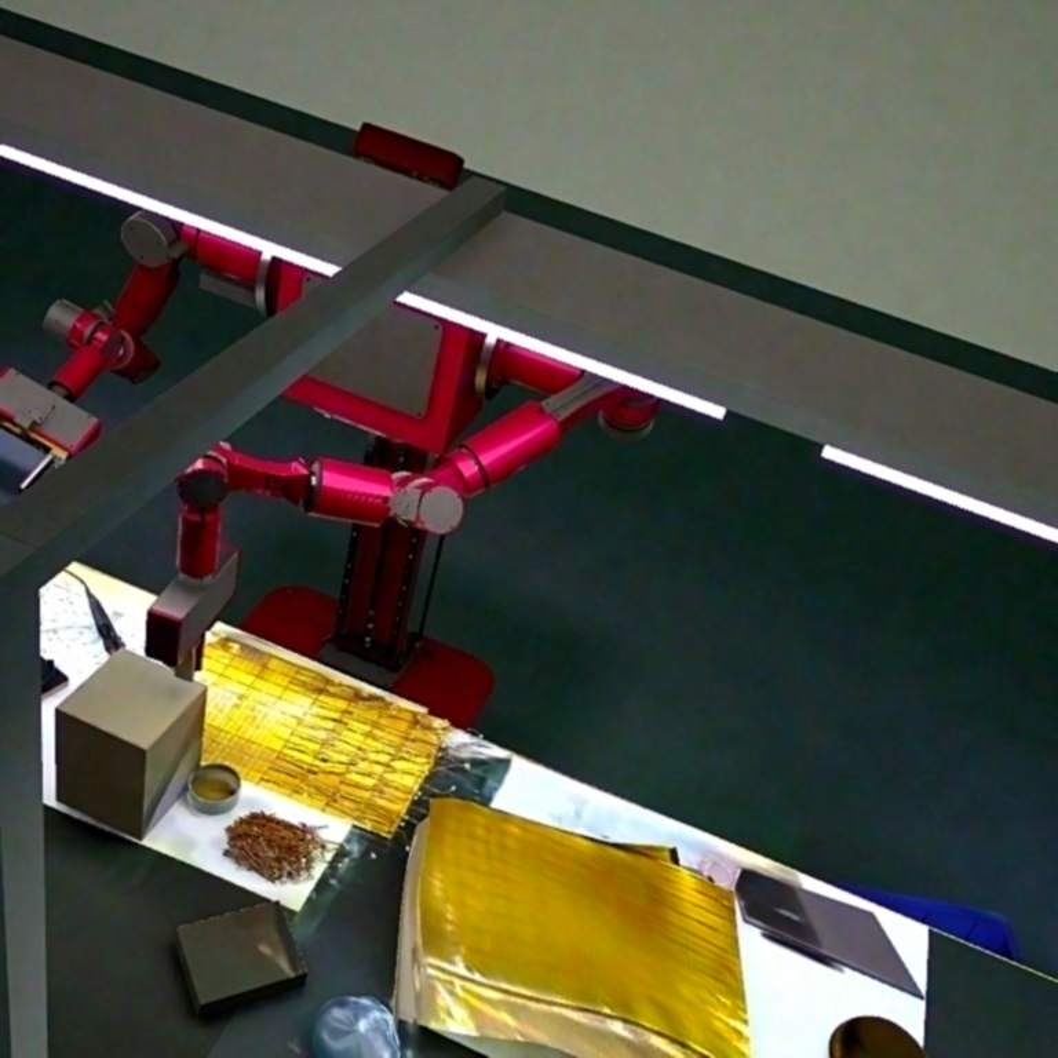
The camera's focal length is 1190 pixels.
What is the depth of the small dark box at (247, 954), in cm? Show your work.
Physical size: about 13.3 cm
Edge pixels: (184, 974), (294, 940)
Size in pixels = sqrt((294 - 184)^2 + (974 - 940)^2) = 115 px
Distance from the camera = focal length * physical size / size in pixels = 1190 * 13.3 / 115 = 137.6 cm
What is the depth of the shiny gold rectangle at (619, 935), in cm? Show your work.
Physical size: about 44.0 cm
Edge pixels: (421, 870), (742, 976)
Size in pixels = sqrt((742 - 421)^2 + (976 - 870)^2) = 338 px
Distance from the camera = focal length * physical size / size in pixels = 1190 * 44.0 / 338 = 154.9 cm
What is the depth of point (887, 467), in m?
1.082
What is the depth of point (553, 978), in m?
1.489
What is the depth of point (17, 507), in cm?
68.1
